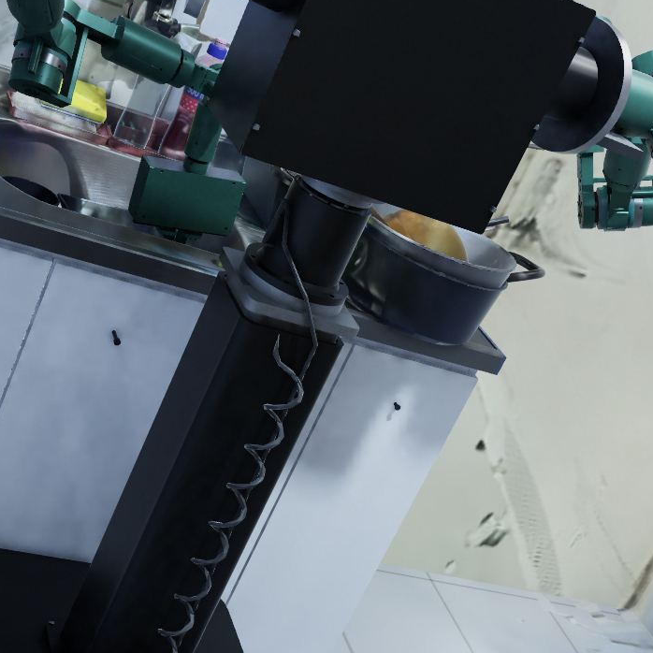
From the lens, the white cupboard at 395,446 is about 2.11 m away.
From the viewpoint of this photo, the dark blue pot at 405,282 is 1.92 m away.
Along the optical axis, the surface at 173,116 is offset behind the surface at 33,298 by 0.48 m.
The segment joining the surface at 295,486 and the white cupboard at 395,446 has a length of 0.17 m.
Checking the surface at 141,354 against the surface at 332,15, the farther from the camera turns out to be the surface at 141,354.
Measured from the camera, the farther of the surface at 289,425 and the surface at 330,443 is the surface at 330,443.
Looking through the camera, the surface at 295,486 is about 2.08 m away.
